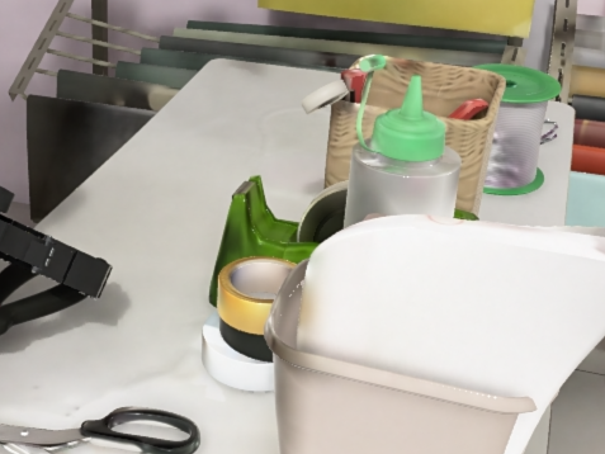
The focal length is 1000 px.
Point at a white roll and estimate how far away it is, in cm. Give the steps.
Location: (228, 364)
Opposite edges: (201, 331), (265, 390)
Size in pixels = √((265 - 201)² + (390 - 331)²) = 87 px
True size ≈ 6.3 cm
Depth = focal length × true size / size in pixels = 1000 × 6.3 / 87 = 72.4 cm
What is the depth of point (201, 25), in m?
2.05
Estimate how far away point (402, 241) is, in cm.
48.6
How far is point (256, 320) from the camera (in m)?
0.68
